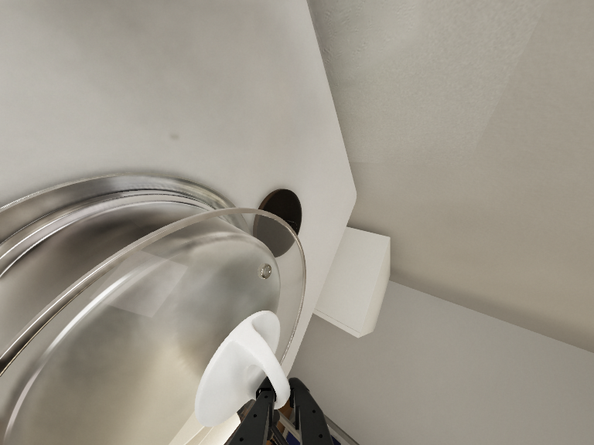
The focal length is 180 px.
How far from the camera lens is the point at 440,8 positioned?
22.2cm

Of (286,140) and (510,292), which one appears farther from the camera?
(510,292)

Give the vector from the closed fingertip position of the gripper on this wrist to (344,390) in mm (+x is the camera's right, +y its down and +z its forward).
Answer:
(395, 1308, 1421)

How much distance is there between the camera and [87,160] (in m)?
0.130

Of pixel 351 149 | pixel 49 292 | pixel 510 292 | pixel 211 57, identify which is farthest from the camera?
pixel 510 292

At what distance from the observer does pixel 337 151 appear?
456 mm

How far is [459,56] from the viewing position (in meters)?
0.252

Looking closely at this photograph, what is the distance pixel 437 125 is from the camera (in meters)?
0.344

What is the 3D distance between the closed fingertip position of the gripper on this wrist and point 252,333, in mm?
44

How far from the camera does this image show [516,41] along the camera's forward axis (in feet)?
0.724

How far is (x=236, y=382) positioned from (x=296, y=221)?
262 mm

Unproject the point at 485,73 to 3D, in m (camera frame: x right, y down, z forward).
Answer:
(0.262, -0.208, 0.255)

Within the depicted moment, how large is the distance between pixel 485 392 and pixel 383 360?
0.623 m

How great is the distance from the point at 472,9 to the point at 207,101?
321 mm

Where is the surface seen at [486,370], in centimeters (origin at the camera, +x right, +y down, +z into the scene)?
(131.8, 102.8, 127.7)

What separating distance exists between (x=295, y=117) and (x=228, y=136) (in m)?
0.138

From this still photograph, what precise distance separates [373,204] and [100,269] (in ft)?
2.346

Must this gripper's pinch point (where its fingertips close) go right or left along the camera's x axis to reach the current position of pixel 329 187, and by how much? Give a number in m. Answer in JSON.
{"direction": "right", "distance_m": 0.081}

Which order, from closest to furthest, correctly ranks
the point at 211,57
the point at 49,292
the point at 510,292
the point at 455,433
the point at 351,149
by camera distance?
1. the point at 49,292
2. the point at 211,57
3. the point at 351,149
4. the point at 510,292
5. the point at 455,433

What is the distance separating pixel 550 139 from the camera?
11.50 inches

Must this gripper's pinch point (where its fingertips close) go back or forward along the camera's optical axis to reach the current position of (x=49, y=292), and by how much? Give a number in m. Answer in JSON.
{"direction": "back", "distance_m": 0.027}

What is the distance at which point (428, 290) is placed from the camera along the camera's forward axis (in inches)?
58.29

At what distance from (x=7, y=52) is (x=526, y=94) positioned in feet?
1.676

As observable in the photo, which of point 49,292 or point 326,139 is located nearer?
point 49,292

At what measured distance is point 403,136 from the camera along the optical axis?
392 mm

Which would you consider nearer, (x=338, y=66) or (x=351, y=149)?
(x=338, y=66)

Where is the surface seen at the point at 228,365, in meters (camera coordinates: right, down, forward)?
(-0.036, 0.076, 0.097)
